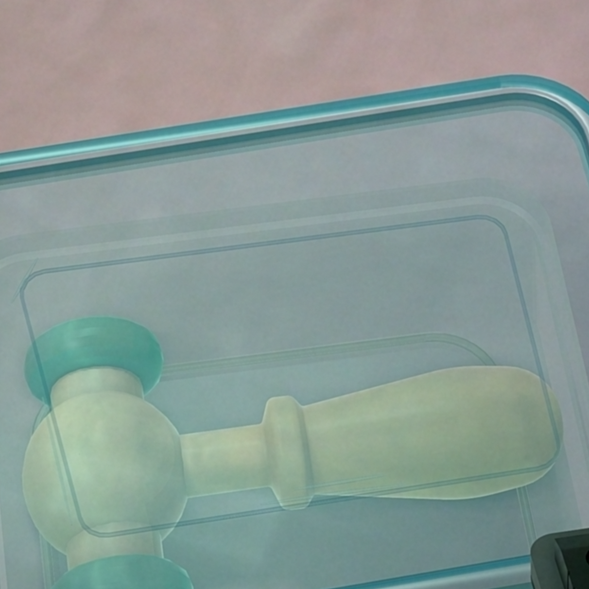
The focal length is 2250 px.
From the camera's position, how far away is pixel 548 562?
1.326ft

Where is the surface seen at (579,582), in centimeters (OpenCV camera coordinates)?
(4.9, 5.0, 39.0)

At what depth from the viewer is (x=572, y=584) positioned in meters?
0.390

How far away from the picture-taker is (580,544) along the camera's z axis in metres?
0.398

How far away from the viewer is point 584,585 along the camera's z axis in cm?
38.9

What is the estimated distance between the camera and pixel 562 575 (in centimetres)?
39.8

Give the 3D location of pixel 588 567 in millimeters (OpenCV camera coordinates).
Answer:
(51, 48, 393)

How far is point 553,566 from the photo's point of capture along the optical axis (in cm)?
40.3

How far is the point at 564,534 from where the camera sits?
41.0 centimetres

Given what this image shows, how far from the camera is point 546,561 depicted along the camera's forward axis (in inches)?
15.92

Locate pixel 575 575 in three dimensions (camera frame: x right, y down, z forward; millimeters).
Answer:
(49, 49, 391)

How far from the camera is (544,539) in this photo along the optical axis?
0.409m
